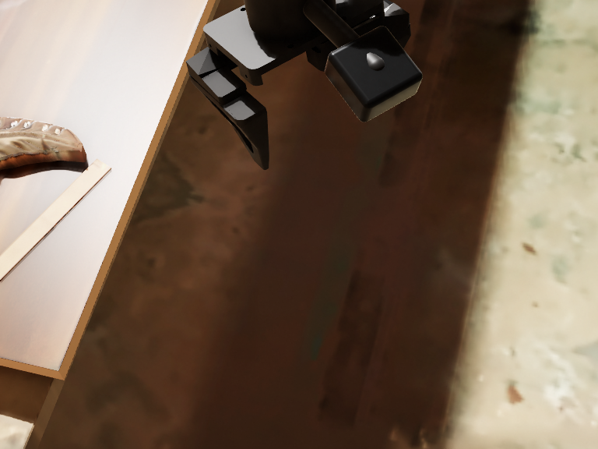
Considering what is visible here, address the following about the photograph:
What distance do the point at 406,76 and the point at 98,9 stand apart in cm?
56.5

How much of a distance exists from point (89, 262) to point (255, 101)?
32.8 cm

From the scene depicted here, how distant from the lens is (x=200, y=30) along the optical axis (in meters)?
1.08

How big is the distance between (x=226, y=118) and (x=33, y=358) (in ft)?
1.01

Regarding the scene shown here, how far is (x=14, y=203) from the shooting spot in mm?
965

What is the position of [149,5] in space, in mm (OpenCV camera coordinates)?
(-154, -224, 1084)

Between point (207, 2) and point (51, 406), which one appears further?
point (207, 2)

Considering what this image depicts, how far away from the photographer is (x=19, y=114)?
1.02 meters

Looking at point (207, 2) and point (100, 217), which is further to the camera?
point (207, 2)

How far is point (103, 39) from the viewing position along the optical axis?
3.488 ft

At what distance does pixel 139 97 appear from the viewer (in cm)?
102.3

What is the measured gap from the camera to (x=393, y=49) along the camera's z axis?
611 mm

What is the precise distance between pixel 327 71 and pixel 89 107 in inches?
18.01

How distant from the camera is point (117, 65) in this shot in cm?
104.5

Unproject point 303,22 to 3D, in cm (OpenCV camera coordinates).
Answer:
(0.3, -12.3, 64.6)

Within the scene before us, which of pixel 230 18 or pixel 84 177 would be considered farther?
pixel 84 177

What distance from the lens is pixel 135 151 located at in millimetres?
989

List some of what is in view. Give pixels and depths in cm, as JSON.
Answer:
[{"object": "light wooden strip", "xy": [79, 185], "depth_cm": 97.0}, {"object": "carved light wooden ornament", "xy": [37, 146], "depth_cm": 98.4}]
